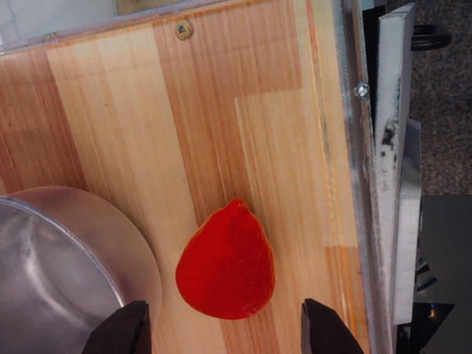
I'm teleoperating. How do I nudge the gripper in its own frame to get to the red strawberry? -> 0.8 centimetres to the right, 0.7 centimetres up, 1.7 centimetres forward
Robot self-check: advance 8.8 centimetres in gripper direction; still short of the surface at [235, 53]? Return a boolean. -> False
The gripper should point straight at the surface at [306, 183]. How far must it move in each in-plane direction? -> 3.4 centimetres to the right, 3.6 centimetres up
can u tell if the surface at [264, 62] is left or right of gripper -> Right
